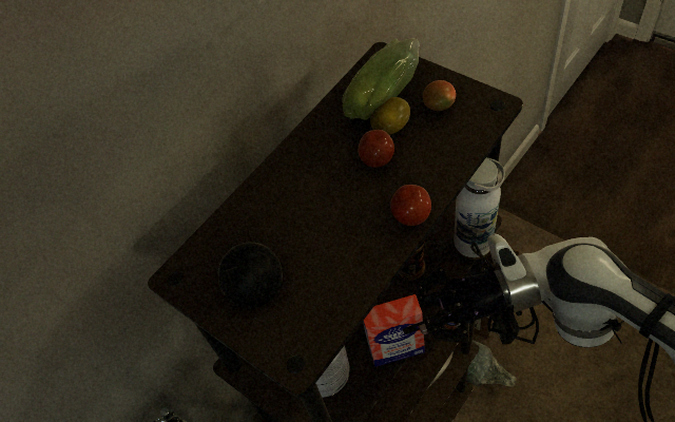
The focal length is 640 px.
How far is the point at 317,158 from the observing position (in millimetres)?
1028

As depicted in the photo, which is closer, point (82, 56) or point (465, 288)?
point (82, 56)

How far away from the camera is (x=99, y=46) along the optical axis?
841mm

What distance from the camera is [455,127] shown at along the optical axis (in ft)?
3.382

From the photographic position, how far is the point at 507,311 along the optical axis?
1.092 meters

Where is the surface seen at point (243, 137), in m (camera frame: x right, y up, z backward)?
(-0.173, 0.134, -1.173)

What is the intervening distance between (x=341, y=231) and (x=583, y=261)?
0.348m

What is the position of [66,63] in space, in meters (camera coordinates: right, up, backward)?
(-0.344, 0.187, -0.814)

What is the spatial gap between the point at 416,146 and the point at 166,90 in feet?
1.298

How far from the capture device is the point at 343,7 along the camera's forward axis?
4.067 ft

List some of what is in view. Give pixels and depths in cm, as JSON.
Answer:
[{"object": "red tomato", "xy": [380, 144], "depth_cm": 96.1}, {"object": "pink sugar box", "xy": [389, 317], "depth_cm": 103.7}]

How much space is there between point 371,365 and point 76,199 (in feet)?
1.952

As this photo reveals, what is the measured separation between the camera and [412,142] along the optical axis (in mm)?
1023

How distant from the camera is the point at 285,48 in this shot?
45.38 inches

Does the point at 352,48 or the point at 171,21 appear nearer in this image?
the point at 171,21

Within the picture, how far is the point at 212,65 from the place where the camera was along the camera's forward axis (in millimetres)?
1025

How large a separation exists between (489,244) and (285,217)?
352mm

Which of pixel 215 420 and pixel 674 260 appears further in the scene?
pixel 674 260
